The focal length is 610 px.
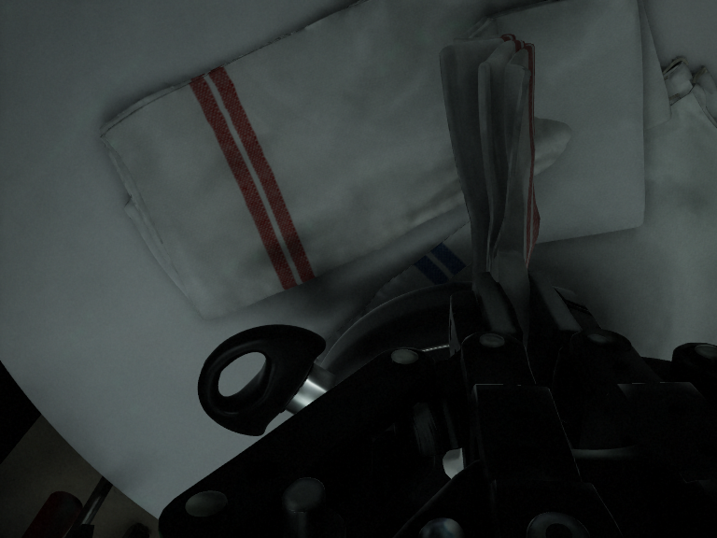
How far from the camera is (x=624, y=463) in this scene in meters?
0.090

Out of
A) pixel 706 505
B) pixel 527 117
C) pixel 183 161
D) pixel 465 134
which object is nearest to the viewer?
pixel 706 505

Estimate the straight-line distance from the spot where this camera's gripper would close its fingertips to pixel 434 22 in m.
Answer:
0.247

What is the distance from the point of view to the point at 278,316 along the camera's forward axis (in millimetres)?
455

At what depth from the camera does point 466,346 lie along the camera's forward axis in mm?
120

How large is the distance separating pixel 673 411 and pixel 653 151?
33.9 cm

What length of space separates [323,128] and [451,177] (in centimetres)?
8.7

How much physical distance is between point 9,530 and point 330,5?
1.691 m

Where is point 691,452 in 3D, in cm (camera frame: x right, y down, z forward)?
(4.5, 2.5, 8.3)

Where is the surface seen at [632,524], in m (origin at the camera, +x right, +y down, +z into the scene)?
(0.036, 0.033, 0.079)

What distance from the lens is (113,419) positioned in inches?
19.87

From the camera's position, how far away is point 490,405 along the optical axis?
0.094 metres

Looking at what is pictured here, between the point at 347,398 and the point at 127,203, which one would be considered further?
the point at 127,203

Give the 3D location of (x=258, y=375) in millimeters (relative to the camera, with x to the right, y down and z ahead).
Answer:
(-59, 62, 359)

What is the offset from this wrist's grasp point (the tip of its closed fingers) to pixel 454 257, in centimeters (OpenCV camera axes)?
(2.7, -1.8, 25.8)

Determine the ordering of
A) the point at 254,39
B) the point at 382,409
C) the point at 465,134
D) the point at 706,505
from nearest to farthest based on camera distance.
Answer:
the point at 706,505 → the point at 382,409 → the point at 465,134 → the point at 254,39

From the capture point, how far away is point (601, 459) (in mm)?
91

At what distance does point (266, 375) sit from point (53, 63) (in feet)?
0.790

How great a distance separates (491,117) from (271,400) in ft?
0.790

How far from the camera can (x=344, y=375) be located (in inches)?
14.30

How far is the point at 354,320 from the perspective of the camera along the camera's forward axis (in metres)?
0.448

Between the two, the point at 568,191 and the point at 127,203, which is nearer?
the point at 568,191

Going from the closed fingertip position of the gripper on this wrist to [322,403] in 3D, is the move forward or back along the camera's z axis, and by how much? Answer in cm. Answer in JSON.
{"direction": "back", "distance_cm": 6.2}

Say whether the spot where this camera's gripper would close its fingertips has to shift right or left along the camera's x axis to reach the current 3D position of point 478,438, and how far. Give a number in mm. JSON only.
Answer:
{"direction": "left", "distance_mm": 21}

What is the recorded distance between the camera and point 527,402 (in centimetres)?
9.5
